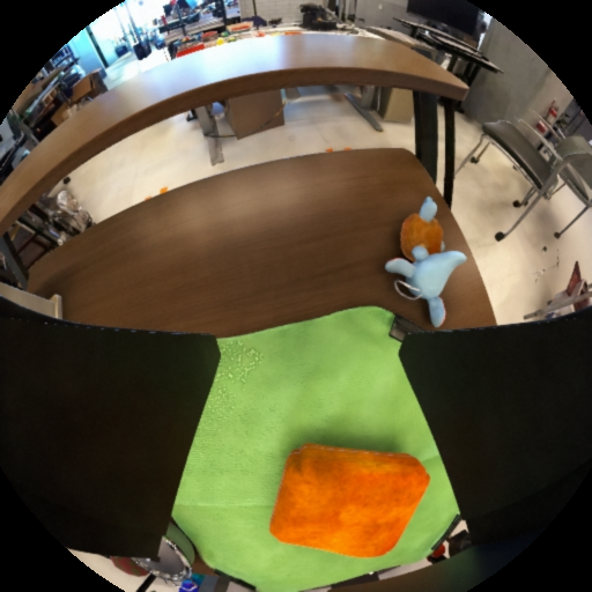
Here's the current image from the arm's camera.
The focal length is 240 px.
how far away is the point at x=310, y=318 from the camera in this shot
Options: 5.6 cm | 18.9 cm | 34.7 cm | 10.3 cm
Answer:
18.9 cm
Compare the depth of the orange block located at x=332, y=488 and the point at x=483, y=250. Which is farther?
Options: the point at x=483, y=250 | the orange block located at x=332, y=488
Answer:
the point at x=483, y=250
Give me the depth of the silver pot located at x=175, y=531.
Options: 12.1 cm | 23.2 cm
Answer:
12.1 cm
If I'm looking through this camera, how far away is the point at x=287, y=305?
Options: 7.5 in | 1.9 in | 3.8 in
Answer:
7.5 in
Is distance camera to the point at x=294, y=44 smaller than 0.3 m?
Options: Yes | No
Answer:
Yes
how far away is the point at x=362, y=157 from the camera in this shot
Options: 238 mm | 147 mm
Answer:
238 mm
